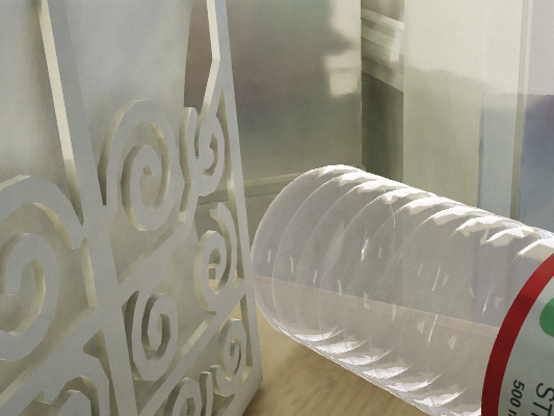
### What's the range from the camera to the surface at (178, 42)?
Relative to the camera, the surface at (178, 42) sits at a depth of 23.2cm.

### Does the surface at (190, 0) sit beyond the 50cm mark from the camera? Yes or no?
No.

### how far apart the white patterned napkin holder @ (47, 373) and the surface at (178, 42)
The real-world distance between the white patterned napkin holder @ (47, 373) and the surface at (178, 42) is approximately 10.6cm.

